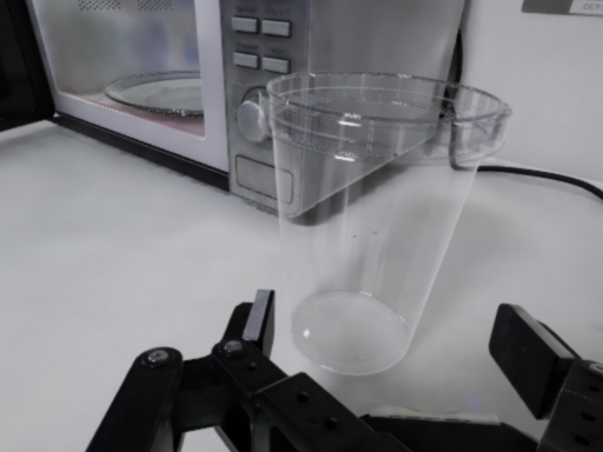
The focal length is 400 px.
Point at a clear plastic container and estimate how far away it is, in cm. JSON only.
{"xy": [335, 163], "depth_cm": 14.1}
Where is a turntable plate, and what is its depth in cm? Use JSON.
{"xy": [151, 86], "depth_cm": 55.6}
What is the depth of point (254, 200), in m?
0.34
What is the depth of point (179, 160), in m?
0.41
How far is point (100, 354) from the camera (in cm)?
21.3
